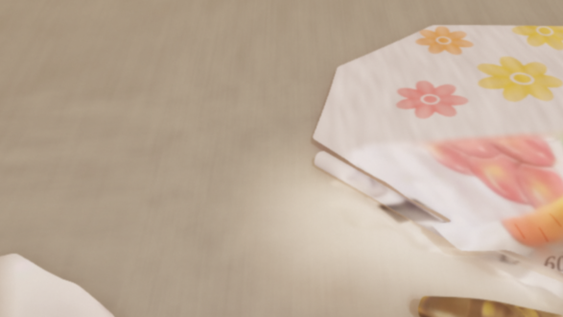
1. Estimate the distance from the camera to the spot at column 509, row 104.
57.3 cm
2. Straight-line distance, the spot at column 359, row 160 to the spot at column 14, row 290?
27.5 cm
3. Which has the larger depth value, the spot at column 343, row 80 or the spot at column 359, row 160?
the spot at column 343, row 80
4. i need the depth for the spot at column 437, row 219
50.3 cm
